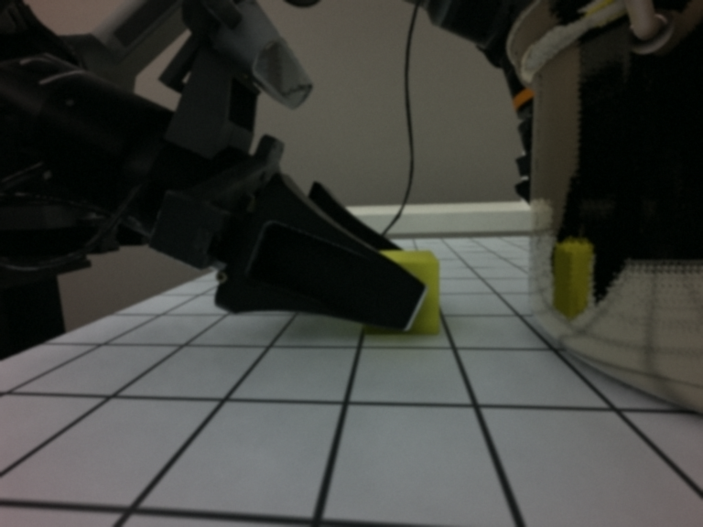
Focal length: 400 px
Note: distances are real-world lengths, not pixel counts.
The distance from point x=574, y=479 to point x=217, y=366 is 12.1 cm.
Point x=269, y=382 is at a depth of 14.0 cm.
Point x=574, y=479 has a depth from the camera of 8.8 cm.
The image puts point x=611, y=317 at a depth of 12.1 cm.
